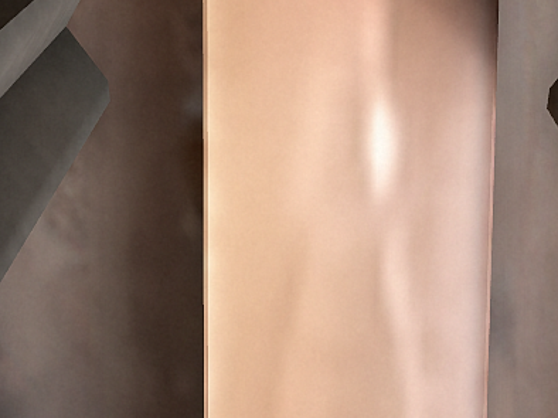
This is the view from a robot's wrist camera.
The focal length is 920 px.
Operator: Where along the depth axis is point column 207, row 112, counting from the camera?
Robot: ~0.113 m
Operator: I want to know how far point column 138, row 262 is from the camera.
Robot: ~0.146 m
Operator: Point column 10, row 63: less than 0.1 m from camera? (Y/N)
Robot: Y
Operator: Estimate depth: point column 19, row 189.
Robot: ~0.086 m
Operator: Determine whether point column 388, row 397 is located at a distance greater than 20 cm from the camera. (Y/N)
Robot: N
